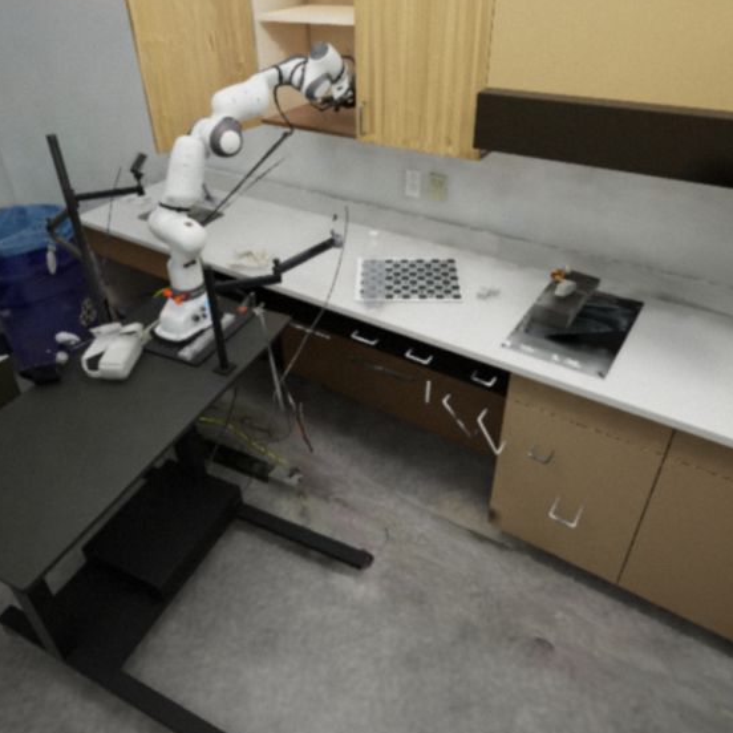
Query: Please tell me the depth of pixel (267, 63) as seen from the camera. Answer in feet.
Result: 7.1 ft
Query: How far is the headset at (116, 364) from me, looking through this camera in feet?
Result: 6.1 ft
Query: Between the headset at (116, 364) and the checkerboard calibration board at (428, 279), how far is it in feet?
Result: 3.7 ft
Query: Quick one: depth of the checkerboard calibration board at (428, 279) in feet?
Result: 7.3 ft
